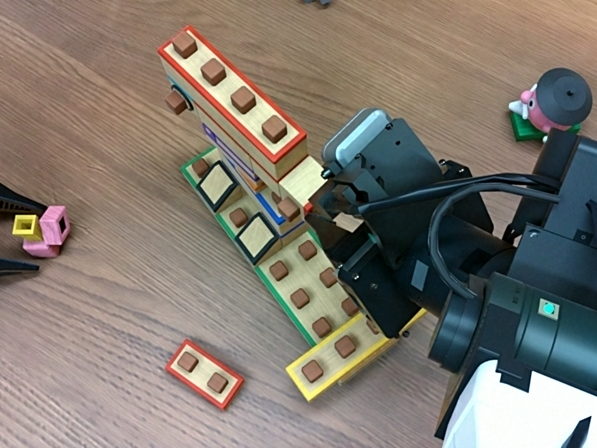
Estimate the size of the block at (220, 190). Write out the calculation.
Actual size ≈ 3.9 cm
Edge pixels: (206, 172), (231, 205)
Size in pixels = sqrt((231 - 206)^2 + (205 - 172)^2) = 41 px
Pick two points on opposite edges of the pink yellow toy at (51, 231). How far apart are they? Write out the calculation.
Actual size ≈ 4.2 cm
Edge pixels: (24, 238), (70, 227)
Size in pixels = sqrt((70 - 24)^2 + (238 - 227)^2) = 47 px
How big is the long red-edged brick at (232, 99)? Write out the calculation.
Actual size ≈ 12.7 cm
Edge pixels: (170, 39), (297, 162)
Size in pixels = sqrt((297 - 170)^2 + (162 - 39)^2) = 177 px
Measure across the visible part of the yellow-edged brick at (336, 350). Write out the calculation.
Actual size ≈ 3.3 cm
Edge pixels: (326, 337), (352, 370)
Size in pixels = sqrt((352 - 326)^2 + (370 - 337)^2) = 42 px
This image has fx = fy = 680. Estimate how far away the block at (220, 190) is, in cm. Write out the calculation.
Distance from the camera = focal length * actual size / size in pixels = 680 * 3.9 / 41 = 64.7 cm
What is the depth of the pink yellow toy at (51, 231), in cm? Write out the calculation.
Distance from the camera = focal length * actual size / size in pixels = 680 * 4.2 / 47 = 60.8 cm
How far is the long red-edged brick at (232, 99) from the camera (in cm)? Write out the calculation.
Distance from the camera = focal length * actual size / size in pixels = 680 * 12.7 / 177 = 48.8 cm
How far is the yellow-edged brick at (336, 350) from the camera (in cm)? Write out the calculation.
Distance from the camera = focal length * actual size / size in pixels = 680 * 3.3 / 42 = 53.4 cm
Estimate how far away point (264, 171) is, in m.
0.50
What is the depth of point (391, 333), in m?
0.43
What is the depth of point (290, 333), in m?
0.61
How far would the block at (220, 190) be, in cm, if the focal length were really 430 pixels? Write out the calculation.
Distance from the camera = focal length * actual size / size in pixels = 430 * 3.9 / 41 = 40.9 cm
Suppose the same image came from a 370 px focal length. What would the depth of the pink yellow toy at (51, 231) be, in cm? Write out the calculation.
Distance from the camera = focal length * actual size / size in pixels = 370 * 4.2 / 47 = 33.1 cm
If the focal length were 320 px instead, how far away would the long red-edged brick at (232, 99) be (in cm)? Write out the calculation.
Distance from the camera = focal length * actual size / size in pixels = 320 * 12.7 / 177 = 23.0 cm
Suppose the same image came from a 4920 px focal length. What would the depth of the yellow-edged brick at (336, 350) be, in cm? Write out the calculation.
Distance from the camera = focal length * actual size / size in pixels = 4920 * 3.3 / 42 = 386.6 cm
